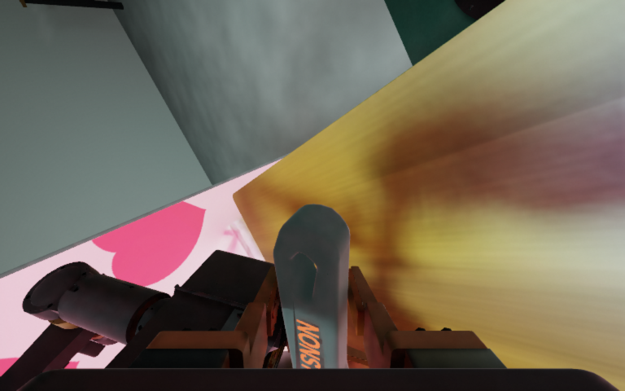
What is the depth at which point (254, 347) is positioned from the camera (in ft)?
0.243

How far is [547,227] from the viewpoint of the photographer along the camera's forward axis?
13.9 cm

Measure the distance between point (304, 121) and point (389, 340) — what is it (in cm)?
129.0

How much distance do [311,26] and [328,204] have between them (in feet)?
3.436

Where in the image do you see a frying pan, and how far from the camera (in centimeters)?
(321, 308), 9.7 centimeters

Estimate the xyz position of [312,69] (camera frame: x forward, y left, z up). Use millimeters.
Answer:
(1086, -2, 605)

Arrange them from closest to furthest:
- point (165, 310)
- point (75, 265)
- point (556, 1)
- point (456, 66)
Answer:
1. point (556, 1)
2. point (456, 66)
3. point (165, 310)
4. point (75, 265)

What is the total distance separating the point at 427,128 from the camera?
0.528 feet

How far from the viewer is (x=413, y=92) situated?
15.7cm

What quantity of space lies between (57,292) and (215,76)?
6.114 feet

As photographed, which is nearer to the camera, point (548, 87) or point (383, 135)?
point (548, 87)

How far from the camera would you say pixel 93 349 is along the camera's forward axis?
245 millimetres

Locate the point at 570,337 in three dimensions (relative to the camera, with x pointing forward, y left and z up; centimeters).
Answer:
(15.5, -17.8, -9.8)

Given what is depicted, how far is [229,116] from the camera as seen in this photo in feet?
5.954

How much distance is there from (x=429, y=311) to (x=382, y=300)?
59 mm

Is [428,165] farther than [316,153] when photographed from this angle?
No

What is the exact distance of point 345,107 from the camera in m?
1.051

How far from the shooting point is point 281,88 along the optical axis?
1284mm
